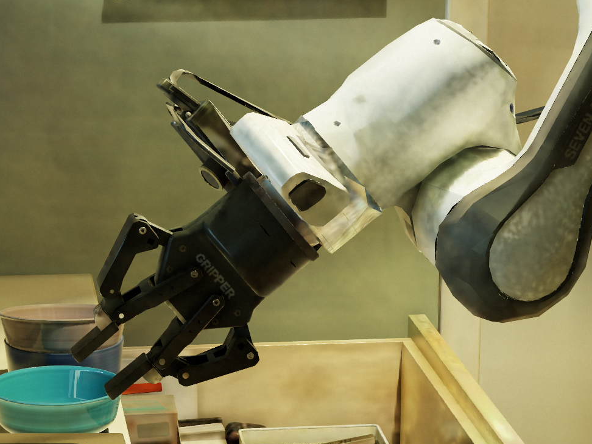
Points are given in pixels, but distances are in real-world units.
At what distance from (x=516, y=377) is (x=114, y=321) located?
1.135 m

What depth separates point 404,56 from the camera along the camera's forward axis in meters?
1.584

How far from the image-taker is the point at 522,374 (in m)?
2.669

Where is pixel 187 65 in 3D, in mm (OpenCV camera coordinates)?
(-118, -170, 2522)

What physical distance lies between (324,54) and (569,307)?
1.365ft

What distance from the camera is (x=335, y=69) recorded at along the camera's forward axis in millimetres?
2546

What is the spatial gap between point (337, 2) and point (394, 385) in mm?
427

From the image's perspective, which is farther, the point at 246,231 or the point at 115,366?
the point at 115,366

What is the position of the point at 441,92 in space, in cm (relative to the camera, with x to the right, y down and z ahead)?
(9.8, -8.8, 157.3)

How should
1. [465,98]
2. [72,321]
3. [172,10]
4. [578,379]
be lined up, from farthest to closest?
[578,379] → [172,10] → [72,321] → [465,98]

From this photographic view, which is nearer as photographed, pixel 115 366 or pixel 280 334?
pixel 115 366

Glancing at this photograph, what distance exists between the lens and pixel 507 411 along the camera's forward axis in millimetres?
2676

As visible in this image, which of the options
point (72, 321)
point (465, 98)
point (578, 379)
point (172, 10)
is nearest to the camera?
point (465, 98)

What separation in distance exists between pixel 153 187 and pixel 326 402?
30.6 cm

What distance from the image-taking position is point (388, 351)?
2565mm

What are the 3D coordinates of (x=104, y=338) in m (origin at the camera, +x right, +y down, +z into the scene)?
(-0.132, 0.081, 1.603)

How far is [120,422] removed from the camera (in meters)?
2.023

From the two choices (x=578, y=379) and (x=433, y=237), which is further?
(x=578, y=379)

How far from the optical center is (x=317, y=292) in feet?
8.526

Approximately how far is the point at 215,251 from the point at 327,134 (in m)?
0.113

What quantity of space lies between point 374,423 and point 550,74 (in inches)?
17.17

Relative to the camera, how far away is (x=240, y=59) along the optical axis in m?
2.529

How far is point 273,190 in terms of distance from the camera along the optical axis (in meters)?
1.589
